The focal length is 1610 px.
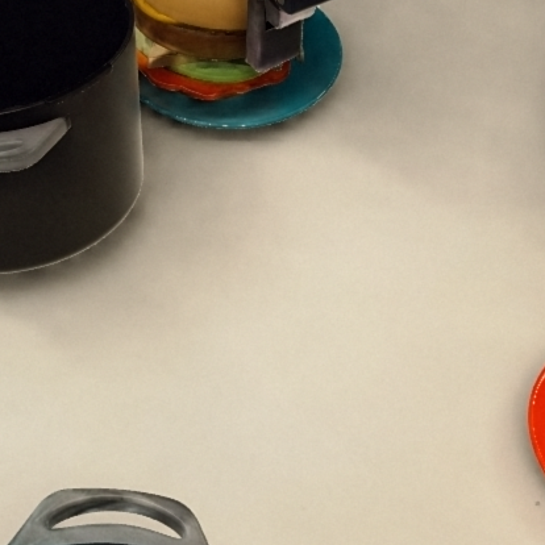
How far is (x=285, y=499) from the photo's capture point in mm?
562

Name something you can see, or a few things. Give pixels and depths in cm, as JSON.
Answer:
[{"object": "black saucepan", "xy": [20, 179], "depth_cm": 56.9}, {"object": "teal pot", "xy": [44, 536], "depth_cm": 45.5}]

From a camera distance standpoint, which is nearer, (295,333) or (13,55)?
(295,333)

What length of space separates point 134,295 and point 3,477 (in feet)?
0.310

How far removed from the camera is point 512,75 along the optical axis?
28.16 inches

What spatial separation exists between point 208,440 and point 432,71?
0.224m

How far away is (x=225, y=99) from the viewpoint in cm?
69.3

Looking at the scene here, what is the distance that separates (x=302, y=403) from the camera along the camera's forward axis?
0.590 m

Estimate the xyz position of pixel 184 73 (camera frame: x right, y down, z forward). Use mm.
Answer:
(-37, -83, 670)

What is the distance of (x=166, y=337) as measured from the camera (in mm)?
608

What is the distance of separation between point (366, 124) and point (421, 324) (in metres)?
0.112

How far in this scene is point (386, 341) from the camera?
24.06 inches

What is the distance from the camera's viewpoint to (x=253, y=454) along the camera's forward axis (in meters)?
0.574

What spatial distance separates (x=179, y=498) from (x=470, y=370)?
4.81 inches

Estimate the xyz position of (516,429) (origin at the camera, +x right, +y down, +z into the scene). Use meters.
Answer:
(0.089, 0.057, 0.586)

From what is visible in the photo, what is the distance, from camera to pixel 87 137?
0.575 metres

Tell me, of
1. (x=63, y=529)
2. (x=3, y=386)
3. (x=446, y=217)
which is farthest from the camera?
(x=446, y=217)

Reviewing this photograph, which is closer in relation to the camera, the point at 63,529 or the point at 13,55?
the point at 63,529
